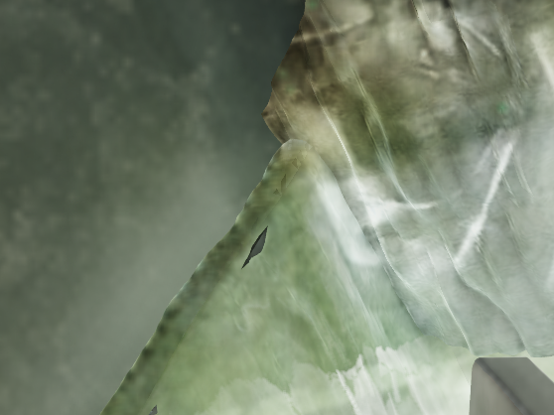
Prompt: Which way in the onboard image, up or down, gets the tool pointing at pixel (8, 21)?
Response: up

Prompt: What is the forward (approach-axis) distance from the jaw tips to pixel (8, 21) (inches)?
Response: 12.2

Prompt: Pixel (510, 239): still ahead of the fingertips after they advance 6 in in the direction they face? True or false?
Response: true

Prompt: Sideways adjustment for pixel (8, 21) (inches)? Use signs: + is left.
Response: 3.6

